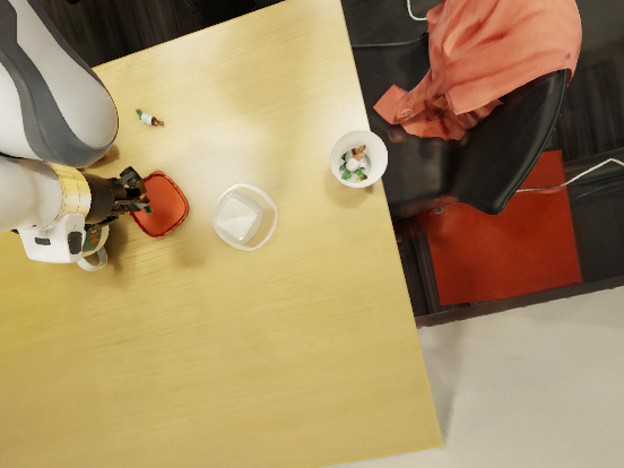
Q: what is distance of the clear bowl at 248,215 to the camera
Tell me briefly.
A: From where the picture was taken, the clear bowl at 248,215 is about 590 millimeters away.
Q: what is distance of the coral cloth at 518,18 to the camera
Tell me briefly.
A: From where the picture was taken, the coral cloth at 518,18 is about 528 millimeters away.
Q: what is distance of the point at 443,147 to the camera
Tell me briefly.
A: From where the picture was taken, the point at 443,147 is about 887 millimeters away.
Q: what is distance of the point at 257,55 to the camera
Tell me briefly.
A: From where the picture was taken, the point at 257,55 is about 644 millimeters away.
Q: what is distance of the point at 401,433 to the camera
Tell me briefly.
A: From where the picture was taken, the point at 401,433 is about 674 millimeters away.
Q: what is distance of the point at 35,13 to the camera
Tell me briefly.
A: From where the picture was taken, the point at 35,13 is about 277 millimeters away.
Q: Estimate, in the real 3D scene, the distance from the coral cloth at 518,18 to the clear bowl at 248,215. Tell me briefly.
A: distance from the coral cloth at 518,18 to the clear bowl at 248,215 is roughly 510 millimeters
